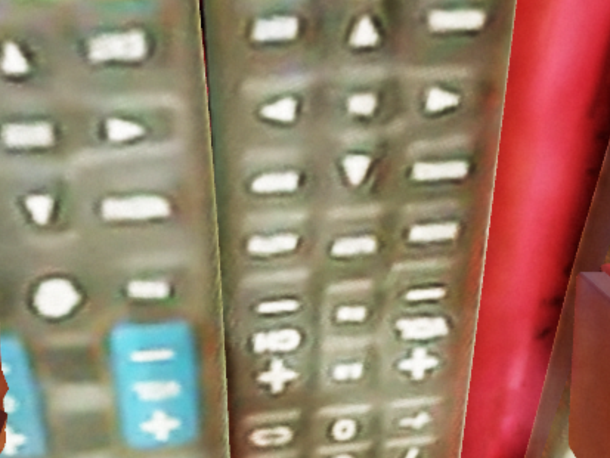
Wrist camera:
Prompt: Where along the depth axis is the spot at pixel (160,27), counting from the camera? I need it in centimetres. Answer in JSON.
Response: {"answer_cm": 12.8}

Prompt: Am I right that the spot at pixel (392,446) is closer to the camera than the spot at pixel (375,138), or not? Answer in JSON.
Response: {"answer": false}

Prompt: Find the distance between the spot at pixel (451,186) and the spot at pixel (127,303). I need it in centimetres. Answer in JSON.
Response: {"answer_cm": 5.1}

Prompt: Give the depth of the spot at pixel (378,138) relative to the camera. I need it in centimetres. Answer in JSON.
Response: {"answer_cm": 14.1}

